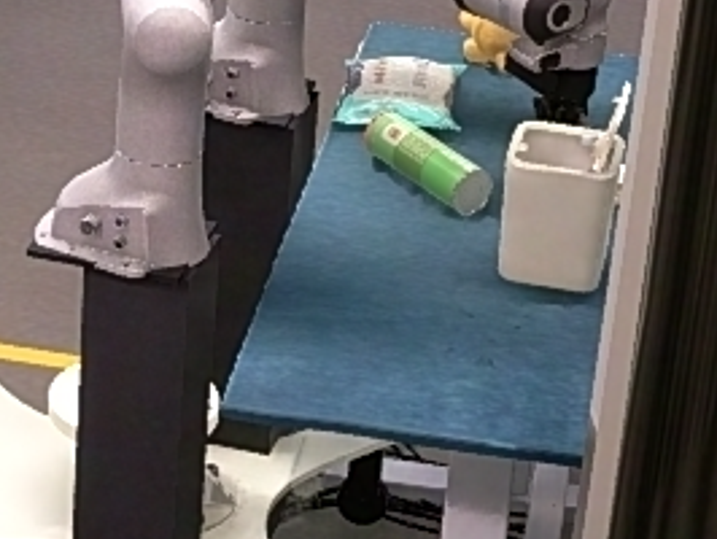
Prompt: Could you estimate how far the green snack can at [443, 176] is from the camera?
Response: 4.00 m

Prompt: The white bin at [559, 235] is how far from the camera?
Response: 3.80 m

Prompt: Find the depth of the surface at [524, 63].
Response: 3.99 m

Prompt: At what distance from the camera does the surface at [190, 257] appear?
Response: 3.81 m

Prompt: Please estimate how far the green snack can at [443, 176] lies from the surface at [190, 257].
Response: 0.39 m

